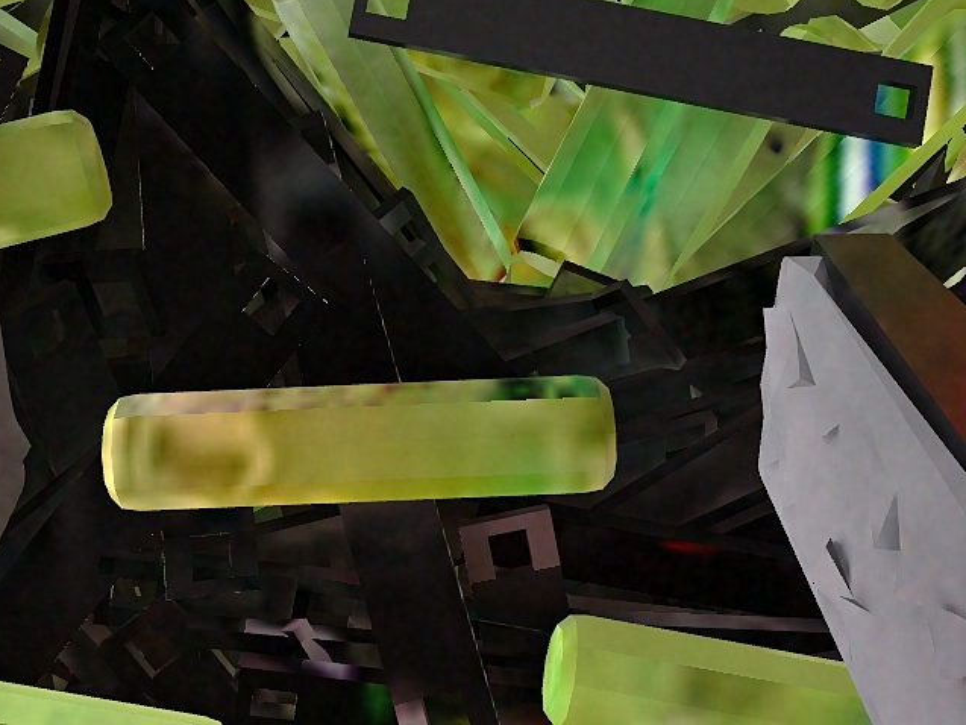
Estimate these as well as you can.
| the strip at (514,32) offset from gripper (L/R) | right by 11 millimetres |
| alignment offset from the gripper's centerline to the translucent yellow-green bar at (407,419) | right by 1 millimetre, down by 11 millimetres |
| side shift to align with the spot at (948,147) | right by 61 millimetres |
